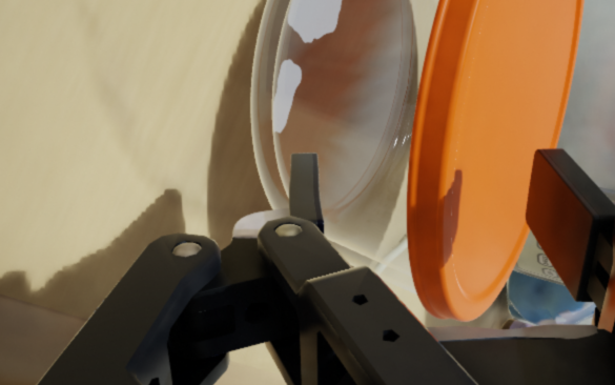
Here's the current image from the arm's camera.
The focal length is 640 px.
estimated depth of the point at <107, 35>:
15.4 centimeters
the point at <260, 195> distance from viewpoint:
22.6 centimeters
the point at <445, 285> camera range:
18.4 centimeters
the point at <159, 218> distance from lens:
18.4 centimeters
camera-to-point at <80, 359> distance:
9.0 centimeters
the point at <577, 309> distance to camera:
58.7 centimeters
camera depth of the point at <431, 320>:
44.6 centimeters
